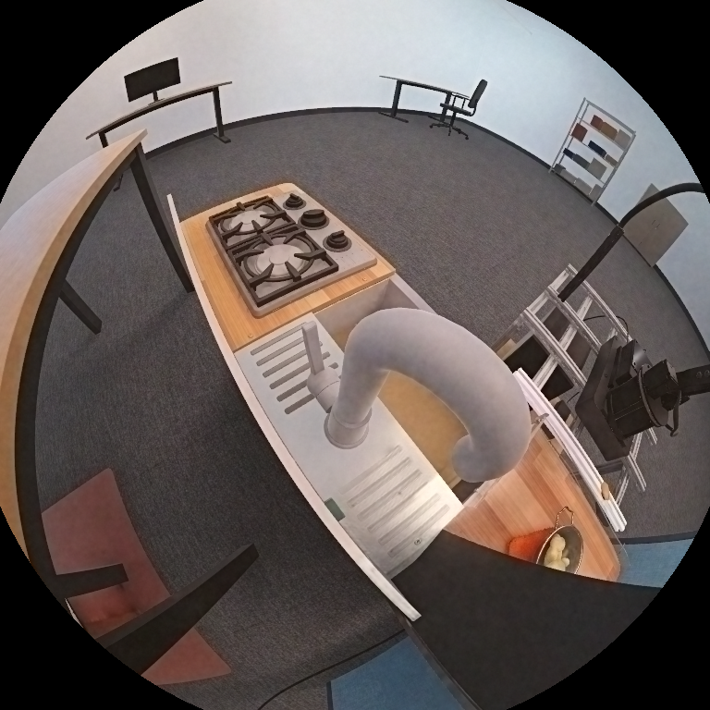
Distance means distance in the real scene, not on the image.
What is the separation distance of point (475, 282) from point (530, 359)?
77.8 cm

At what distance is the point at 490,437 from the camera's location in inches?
3.23

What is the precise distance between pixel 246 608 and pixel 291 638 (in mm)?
165

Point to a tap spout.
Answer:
(379,342)

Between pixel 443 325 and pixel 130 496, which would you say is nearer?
pixel 443 325

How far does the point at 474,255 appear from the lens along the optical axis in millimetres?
1297

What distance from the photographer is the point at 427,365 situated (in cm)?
8.6

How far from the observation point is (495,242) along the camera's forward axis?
140.6cm

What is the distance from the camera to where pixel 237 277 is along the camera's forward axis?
35.7 centimetres

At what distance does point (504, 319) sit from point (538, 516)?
1034 mm

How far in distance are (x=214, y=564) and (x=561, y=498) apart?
87.2cm

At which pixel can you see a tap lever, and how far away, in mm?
[314, 382], 249 mm

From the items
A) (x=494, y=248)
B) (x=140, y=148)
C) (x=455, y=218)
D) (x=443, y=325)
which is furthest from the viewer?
(x=455, y=218)

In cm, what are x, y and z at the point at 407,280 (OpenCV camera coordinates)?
(23.1, -32.9, 112.8)

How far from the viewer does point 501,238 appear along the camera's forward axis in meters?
1.452

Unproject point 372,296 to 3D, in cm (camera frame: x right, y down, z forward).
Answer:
(2.8, -9.6, 42.9)

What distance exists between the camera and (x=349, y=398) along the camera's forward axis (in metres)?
0.164

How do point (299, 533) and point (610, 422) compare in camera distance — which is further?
point (299, 533)

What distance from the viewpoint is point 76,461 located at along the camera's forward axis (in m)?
0.568
